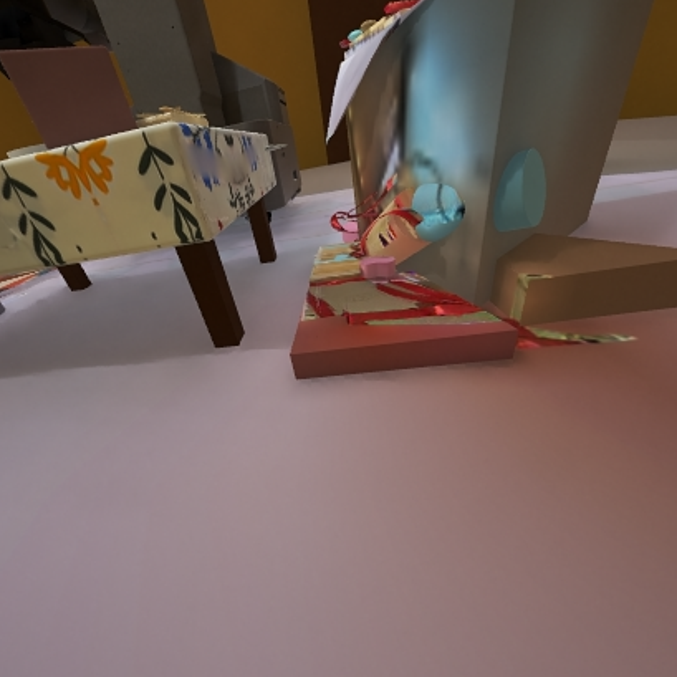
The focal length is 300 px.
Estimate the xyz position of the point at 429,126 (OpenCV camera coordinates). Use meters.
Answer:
(0.090, -0.222, 0.300)

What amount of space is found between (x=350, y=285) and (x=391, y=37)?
269 millimetres

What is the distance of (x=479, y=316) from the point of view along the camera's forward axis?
0.280 metres

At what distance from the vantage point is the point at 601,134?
417 millimetres

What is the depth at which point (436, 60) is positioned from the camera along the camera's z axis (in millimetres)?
265

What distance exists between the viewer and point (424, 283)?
13.59 inches

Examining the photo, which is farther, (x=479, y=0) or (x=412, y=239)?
(x=412, y=239)

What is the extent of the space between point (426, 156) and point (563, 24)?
0.131 metres

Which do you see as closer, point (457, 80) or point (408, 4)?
point (457, 80)

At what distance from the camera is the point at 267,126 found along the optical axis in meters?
0.615

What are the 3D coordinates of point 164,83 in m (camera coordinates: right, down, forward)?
(-0.417, -0.618, 0.613)

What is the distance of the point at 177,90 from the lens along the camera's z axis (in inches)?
24.48

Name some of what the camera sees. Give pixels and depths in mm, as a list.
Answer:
- craft decoration (391, 229): 357 mm
- craft board (358, 305): 322 mm

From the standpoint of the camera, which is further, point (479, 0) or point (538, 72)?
point (538, 72)

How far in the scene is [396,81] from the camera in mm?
320

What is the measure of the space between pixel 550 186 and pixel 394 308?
240 millimetres

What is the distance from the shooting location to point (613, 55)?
0.346 metres

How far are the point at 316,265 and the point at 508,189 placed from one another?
24.2 cm
